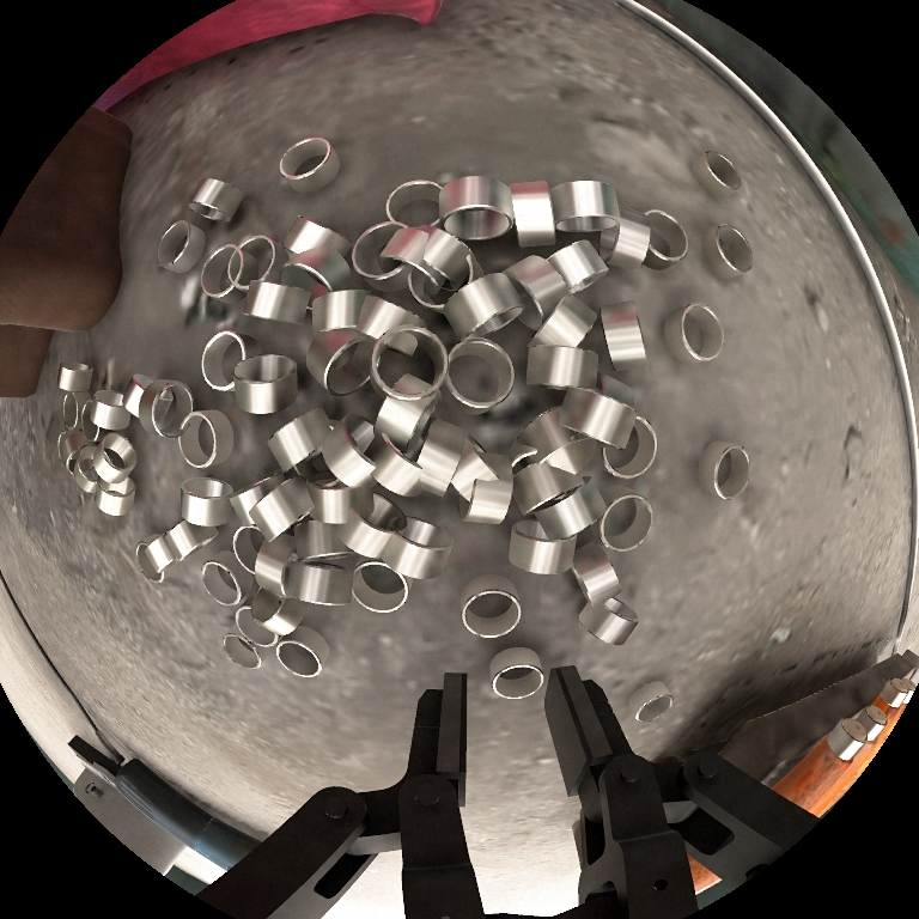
[request] how wide would u say the loose silver ring at (434, 350) is
I need it in centimetres. Just the number.
[reply] 1.7
[request] Tell me the distance between the loose silver ring at (434, 350) and the metal ring at (530, 659). I need it in centimetres. Just the number.
[reply] 9.6
[request] At what distance from the camera does the metal ring at (530, 659) appear (centimetres)? Just the number.
[reply] 9.9
